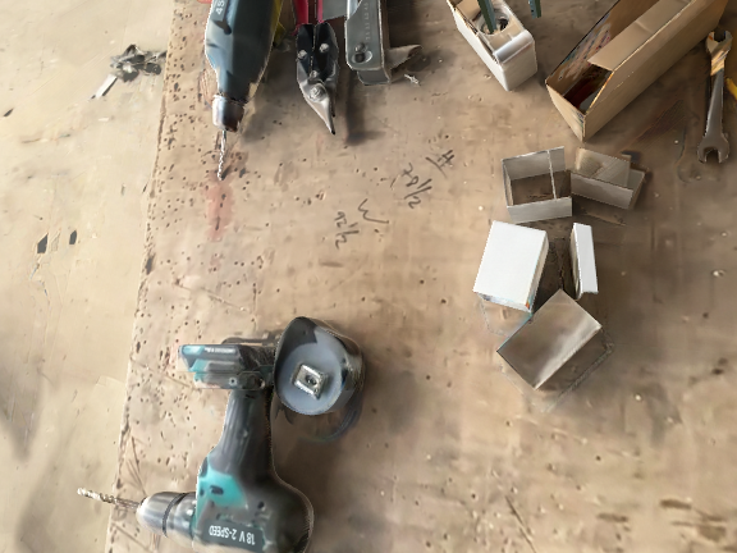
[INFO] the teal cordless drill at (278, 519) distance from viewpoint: 44 centimeters.
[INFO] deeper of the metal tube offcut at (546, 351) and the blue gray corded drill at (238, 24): The blue gray corded drill.
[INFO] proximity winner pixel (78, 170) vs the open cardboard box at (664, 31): The open cardboard box at (664, 31).
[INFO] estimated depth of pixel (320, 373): 47 centimeters.
